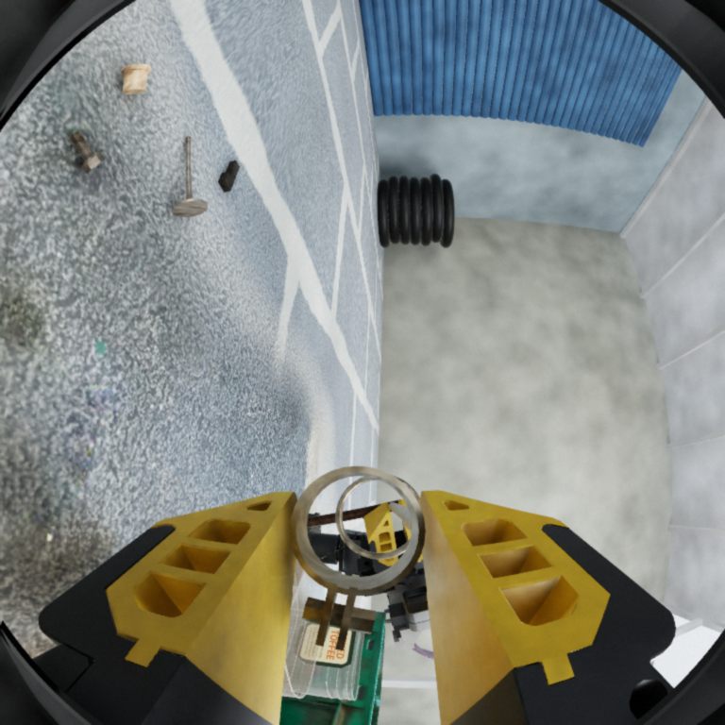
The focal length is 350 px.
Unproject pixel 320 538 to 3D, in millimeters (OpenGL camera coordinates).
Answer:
(-82, -342, -626)

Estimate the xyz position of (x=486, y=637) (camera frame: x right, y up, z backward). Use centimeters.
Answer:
(1.7, -3.8, -3.6)

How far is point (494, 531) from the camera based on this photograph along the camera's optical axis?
0.068 m

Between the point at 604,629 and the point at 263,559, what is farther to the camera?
the point at 263,559

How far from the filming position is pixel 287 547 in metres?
0.079

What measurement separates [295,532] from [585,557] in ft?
0.209

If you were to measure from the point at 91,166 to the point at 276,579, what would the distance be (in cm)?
24.8

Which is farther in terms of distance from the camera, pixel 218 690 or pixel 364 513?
pixel 364 513

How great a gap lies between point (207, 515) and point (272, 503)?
0.054 ft

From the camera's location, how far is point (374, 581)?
7.8cm

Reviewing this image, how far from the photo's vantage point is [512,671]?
0.087 feet

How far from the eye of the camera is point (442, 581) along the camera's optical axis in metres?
0.062

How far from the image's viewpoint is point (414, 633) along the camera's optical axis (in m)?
0.257

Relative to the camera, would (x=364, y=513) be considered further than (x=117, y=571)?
Yes

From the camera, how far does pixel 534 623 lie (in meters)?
0.048

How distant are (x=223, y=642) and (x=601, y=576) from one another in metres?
0.059

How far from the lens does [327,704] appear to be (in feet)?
1.208
